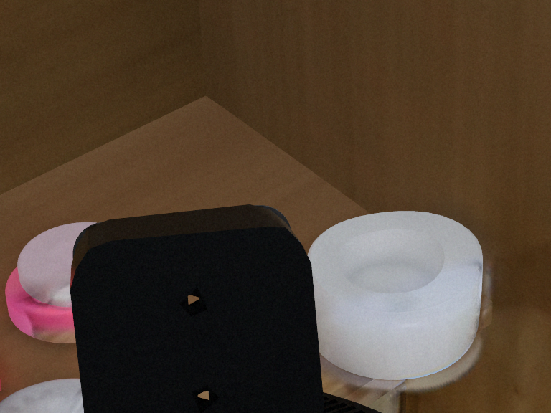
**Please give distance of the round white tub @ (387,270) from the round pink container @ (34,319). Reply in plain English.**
The distance of the round white tub @ (387,270) from the round pink container @ (34,319) is about 15.2 centimetres.

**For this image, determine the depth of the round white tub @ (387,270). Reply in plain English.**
From the viewpoint of this photo, the round white tub @ (387,270) is 70.2 centimetres away.

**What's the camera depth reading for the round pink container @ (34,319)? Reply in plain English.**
The round pink container @ (34,319) has a depth from the camera of 70.1 centimetres.

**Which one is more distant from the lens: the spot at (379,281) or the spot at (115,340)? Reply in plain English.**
Between the spot at (379,281) and the spot at (115,340), the more distant from the lens is the spot at (379,281).

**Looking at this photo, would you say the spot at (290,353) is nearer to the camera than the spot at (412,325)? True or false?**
True

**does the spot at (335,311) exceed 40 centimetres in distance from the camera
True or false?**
True

